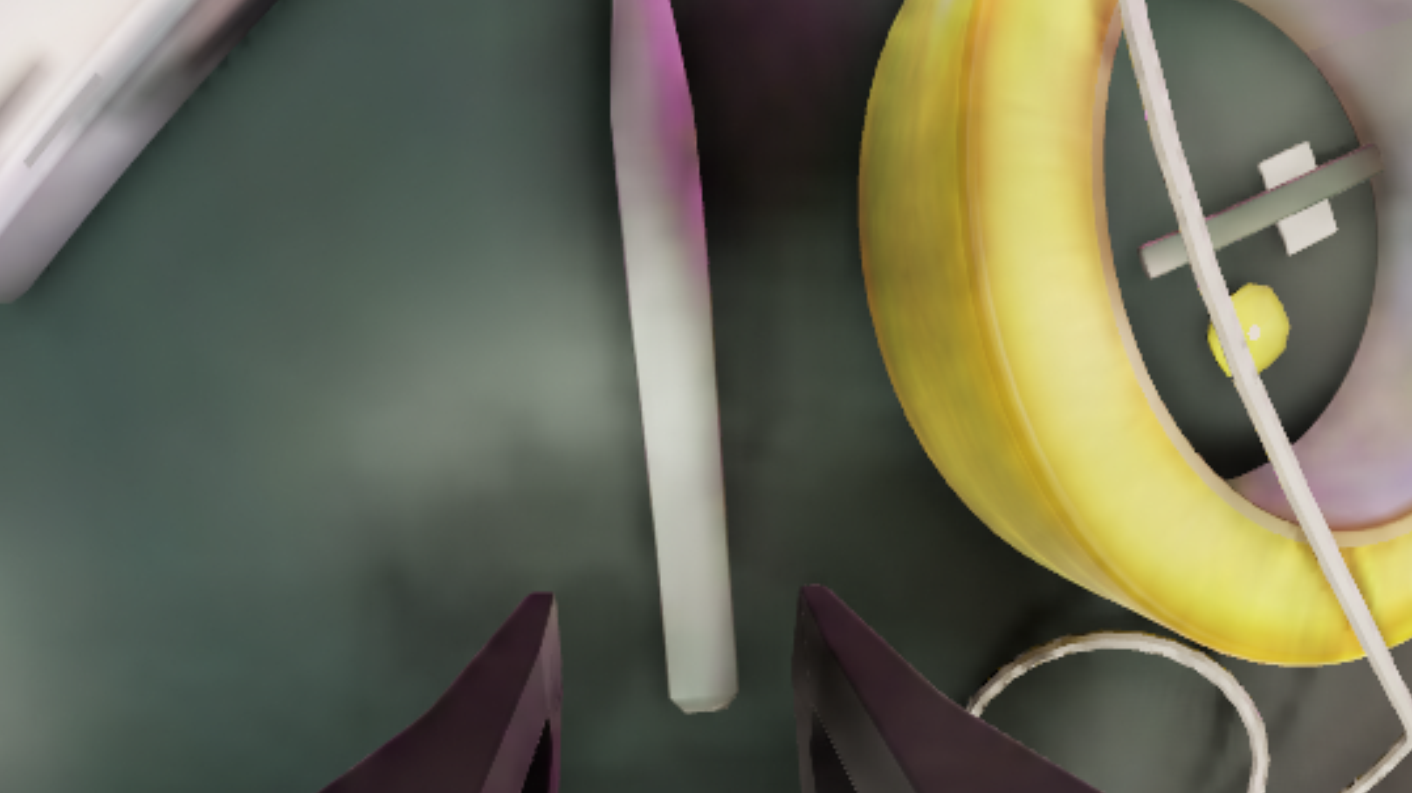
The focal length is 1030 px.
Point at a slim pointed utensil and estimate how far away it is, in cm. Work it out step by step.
Location: (711, 632)
Edges: (623, 261), (706, 253)
Span in pixels = √((706 - 623)² + (261 - 253)²) = 83 px
Real span ≈ 1.1 cm
Depth = focal length × real span / span in pixels = 1030 × 1.1 / 83 = 13.7 cm
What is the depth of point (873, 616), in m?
0.139
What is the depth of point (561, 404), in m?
0.140
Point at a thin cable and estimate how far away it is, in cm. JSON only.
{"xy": [1159, 121], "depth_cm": 8.7}
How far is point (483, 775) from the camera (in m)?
0.070
